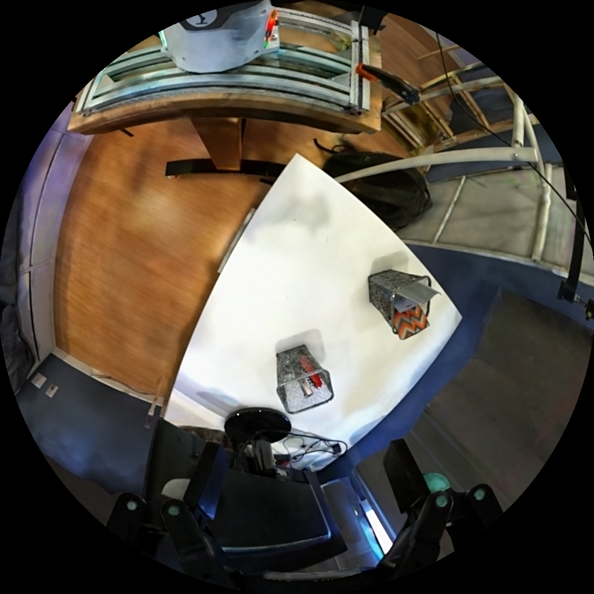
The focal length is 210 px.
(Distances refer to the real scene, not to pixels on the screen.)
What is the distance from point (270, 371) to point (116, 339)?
128.5cm

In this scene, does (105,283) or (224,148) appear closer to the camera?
(224,148)

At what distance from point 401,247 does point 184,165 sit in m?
0.902

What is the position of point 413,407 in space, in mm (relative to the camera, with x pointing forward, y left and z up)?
(604, -432, -410)

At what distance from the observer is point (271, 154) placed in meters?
0.880

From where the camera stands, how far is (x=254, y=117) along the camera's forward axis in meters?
0.271

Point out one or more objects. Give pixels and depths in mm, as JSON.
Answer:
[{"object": "mesh basket", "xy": [389, 271], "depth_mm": 403}]

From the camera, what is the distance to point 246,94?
20.1 centimetres

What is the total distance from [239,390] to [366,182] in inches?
35.14

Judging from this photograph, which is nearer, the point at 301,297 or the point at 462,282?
the point at 301,297

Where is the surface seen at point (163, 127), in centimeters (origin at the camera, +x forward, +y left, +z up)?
(66.1, 70.5, 89.9)

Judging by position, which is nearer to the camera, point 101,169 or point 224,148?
point 224,148

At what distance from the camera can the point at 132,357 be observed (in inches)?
41.98

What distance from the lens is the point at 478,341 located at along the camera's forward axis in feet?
1.361

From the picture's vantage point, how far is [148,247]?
887mm

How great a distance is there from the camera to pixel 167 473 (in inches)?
8.06

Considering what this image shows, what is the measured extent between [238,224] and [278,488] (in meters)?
1.073

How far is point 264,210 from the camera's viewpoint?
321 mm
